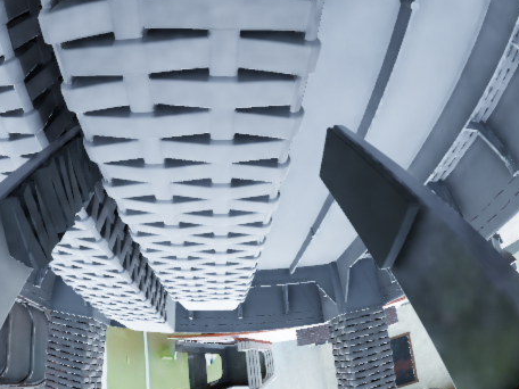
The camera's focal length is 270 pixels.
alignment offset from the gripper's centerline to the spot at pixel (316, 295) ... 141 mm to the right, 294 mm down.
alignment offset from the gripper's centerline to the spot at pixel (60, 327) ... 211 mm to the left, 262 mm down.
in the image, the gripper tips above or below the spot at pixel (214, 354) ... Above.
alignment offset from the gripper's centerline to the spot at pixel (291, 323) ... 97 mm to the right, 310 mm down.
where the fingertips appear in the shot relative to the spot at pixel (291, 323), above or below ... Above.
